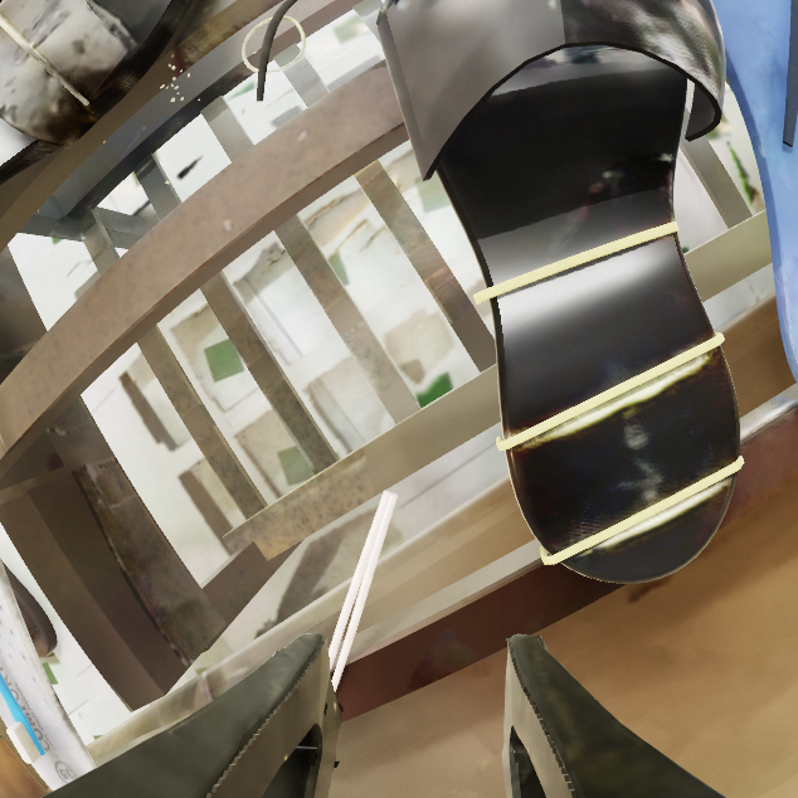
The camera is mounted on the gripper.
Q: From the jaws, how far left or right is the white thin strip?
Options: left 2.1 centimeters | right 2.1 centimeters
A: left 2.1 centimeters
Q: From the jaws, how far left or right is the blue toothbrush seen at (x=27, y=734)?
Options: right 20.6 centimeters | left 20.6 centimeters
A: left 20.6 centimeters
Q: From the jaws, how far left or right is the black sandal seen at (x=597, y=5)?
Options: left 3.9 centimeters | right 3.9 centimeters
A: right 3.9 centimeters
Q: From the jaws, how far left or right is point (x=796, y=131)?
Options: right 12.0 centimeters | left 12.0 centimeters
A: right 12.0 centimeters
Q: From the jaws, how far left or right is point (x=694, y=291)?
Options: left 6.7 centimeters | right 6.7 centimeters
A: right 6.7 centimeters
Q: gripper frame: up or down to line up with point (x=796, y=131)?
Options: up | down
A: up
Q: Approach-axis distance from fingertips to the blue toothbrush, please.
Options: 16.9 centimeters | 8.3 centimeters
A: 8.3 centimeters
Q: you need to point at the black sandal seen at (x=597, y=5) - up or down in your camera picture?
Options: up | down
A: up
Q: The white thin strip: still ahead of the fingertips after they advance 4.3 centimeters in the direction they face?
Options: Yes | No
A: Yes
